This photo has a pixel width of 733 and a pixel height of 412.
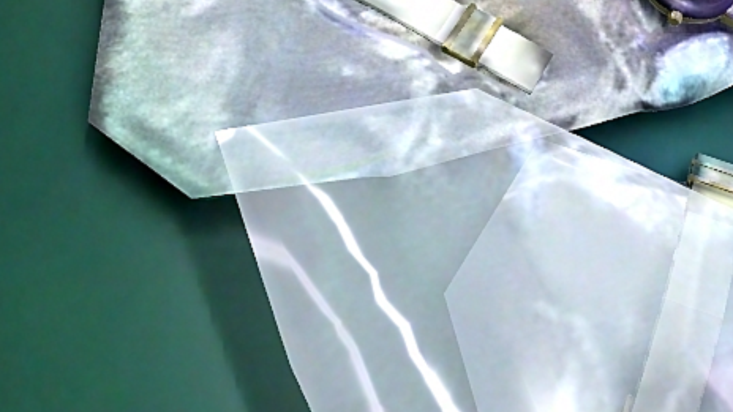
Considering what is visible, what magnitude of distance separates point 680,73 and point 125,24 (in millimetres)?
173

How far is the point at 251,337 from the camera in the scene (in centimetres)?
28.8

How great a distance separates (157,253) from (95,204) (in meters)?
0.02

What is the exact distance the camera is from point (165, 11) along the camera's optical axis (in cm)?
31.0

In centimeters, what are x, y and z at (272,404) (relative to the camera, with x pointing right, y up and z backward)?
(-2.4, -5.3, -28.1)

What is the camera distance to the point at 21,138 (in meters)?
0.31

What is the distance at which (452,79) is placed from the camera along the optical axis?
0.31m

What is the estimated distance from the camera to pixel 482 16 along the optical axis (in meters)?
0.31

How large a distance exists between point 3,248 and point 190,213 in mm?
49

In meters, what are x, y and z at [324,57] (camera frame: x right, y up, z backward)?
(-0.012, 0.045, -0.307)

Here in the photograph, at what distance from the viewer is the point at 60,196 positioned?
302 mm

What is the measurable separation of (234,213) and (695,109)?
0.509ft

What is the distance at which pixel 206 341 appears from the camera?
11.31 inches

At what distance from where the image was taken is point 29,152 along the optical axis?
1.006ft

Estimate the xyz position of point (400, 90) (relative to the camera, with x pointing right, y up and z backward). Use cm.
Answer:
(1.0, 3.5, -30.4)

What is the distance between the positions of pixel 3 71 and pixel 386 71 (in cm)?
11.2

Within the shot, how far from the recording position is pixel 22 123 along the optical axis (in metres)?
0.31

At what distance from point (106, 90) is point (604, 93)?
0.485ft
